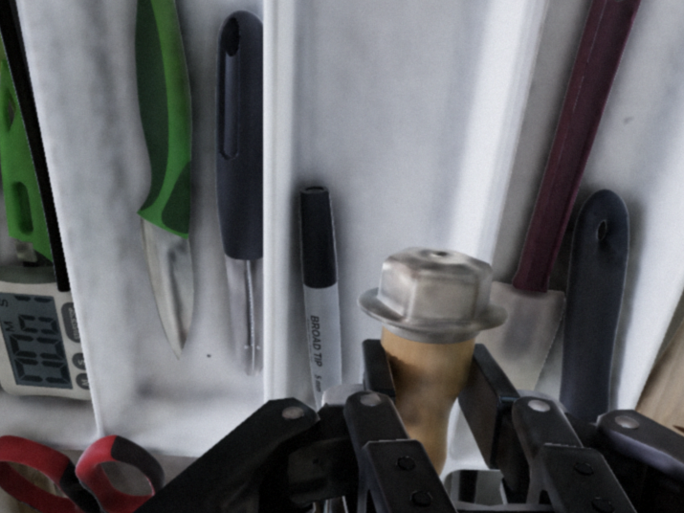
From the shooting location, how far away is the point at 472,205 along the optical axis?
229 mm

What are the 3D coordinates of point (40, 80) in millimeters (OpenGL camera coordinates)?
(-119, 69, -198)

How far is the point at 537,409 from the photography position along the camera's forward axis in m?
0.119

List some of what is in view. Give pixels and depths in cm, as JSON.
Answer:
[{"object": "green paring knife", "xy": [167, 216], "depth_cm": 25.5}, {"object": "maroon handled spatula", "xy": [600, 47], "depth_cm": 22.3}, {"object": "black handled utensil", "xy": [596, 323], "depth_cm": 25.9}, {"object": "marker", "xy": [326, 329], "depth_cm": 27.3}]

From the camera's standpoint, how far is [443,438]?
0.160 m

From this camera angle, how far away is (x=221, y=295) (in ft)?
0.934

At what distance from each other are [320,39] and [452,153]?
0.269 feet

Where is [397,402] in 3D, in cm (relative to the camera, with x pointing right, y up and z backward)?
(1.7, -4.5, -15.4)

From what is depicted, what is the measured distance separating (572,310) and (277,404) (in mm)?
198

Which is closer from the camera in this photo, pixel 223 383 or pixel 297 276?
pixel 297 276

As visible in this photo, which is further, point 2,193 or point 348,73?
point 2,193

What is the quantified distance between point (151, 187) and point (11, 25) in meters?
0.085

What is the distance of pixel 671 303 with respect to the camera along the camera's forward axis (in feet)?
0.781

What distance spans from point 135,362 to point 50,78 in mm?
166

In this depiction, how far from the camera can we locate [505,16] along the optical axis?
19.9cm

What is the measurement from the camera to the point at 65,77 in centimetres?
21.2

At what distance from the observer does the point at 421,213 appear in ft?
0.864

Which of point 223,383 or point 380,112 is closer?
point 380,112
